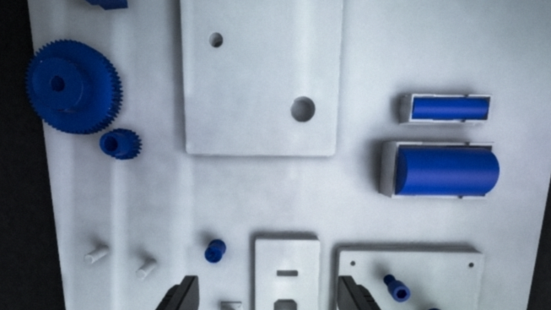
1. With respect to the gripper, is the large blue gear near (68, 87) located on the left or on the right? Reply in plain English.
In this image, the large blue gear near (68, 87) sits on the gripper's left.
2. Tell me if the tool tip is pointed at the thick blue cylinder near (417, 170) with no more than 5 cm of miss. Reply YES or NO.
NO
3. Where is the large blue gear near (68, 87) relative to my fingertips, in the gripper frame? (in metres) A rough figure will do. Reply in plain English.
In the gripper frame, the offset from the fingertips to the large blue gear near (68, 87) is 0.13 m left, 0.12 m up and 0.03 m forward.
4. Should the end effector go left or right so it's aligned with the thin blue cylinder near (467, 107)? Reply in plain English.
Measured against the claw, the thin blue cylinder near (467, 107) lies right.
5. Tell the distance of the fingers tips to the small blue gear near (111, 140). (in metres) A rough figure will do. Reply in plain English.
From the end effector fingertips to the small blue gear near (111, 140) it is 0.15 m.
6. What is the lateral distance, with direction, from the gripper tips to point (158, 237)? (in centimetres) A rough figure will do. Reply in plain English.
The left/right displacement of point (158, 237) relative to the tool tip is 9 cm left.
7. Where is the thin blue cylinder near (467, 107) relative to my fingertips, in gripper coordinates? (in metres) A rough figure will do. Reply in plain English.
The fingertips will meet the thin blue cylinder near (467, 107) after a gripper-frame move of 0.13 m right, 0.11 m up and 0.03 m forward.
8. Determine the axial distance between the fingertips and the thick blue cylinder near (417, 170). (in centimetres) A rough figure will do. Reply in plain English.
The forward offset of the thick blue cylinder near (417, 170) from the gripper's fingertips along the gripper's axis is 1 cm.
